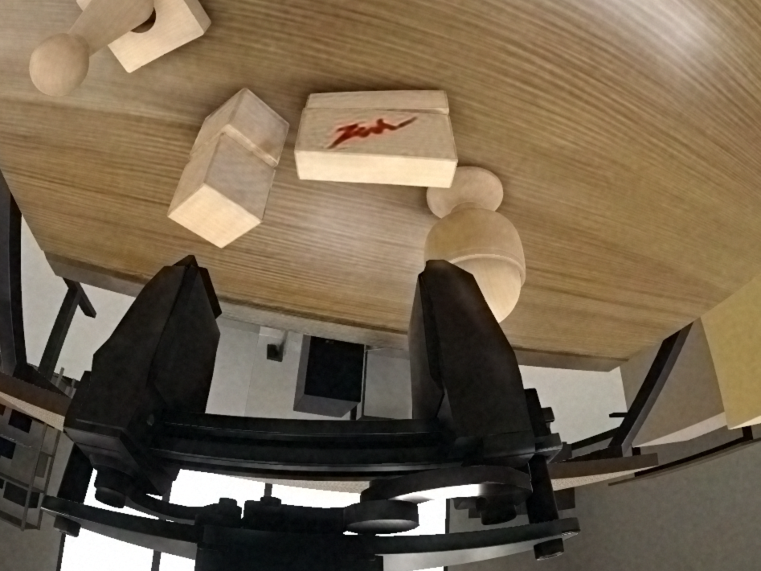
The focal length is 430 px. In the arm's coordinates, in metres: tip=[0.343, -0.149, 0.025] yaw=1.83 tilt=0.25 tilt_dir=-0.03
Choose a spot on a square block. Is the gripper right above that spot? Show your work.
Square block: at (179, 4)
Spot straight below the gripper: (344, 68)
Offset right in the image ≈ -0.063 m
Offset up in the image ≈ 0.038 m
Image right, in the arm's axes = (cos(yaw), sin(yaw)) = (cos(1.83), sin(1.83)) = (-0.256, 0.967)
Image up, in the arm's axes = (-sin(yaw), cos(yaw)) = (-0.967, -0.256)
Move = offset right × image right + offset up × image up = -0.063 × (-0.256, 0.967) + 0.038 × (-0.967, -0.256) = (-0.021, -0.071) m
Goal = tip + move = (0.343, -0.149) + (-0.021, -0.071) = (0.322, -0.220) m
Distance to move = √((-0.021)² + (-0.071)²) = 0.074 m
Lined up (within 0.02 m)? 0.074 ≥ 0.02, so no
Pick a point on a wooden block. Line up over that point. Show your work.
Wooden block: at (376, 149)
Spot straight below the gripper: (344, 68)
Offset right in the image ≈ 0.015 m
Offset up in the image ≈ -0.009 m
Image right, in the arm's axes = (cos(yaw), sin(yaw)) = (cos(1.83), sin(1.83)) = (-0.256, 0.967)
Image up, in the arm's axes = (-sin(yaw), cos(yaw)) = (-0.967, -0.256)
Move = offset right × image right + offset up × image up = 0.015 × (-0.256, 0.967) + (-0.009) × (-0.967, -0.256) = (0.005, 0.017) m
Goal = tip + move = (0.343, -0.149) + (0.005, 0.017) = (0.348, -0.132) m
Distance to move = √(0.005² + 0.017²) = 0.018 m
Lined up to begin with (within 0.02 m)? 0.018 < 0.02, so yes
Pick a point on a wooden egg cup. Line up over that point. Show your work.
Wooden egg cup: at (476, 216)
Spot straight below the gripper: (344, 68)
Offset right in the image ≈ 0.062 m
Offset up in the image ≈ -0.048 m
Image right, in the arm's axes = (cos(yaw), sin(yaw)) = (cos(1.83), sin(1.83)) = (-0.256, 0.967)
Image up, in the arm's axes = (-sin(yaw), cos(yaw)) = (-0.967, -0.256)
Move = offset right × image right + offset up × image up = 0.062 × (-0.256, 0.967) + (-0.048) × (-0.967, -0.256) = (0.031, 0.072) m
Goal = tip + move = (0.343, -0.149) + (0.031, 0.072) = (0.374, -0.077) m
Distance to move = √(0.031² + 0.072²) = 0.078 m
Lined up to begin with (within 0.02 m)? 0.078 ≥ 0.02, so no
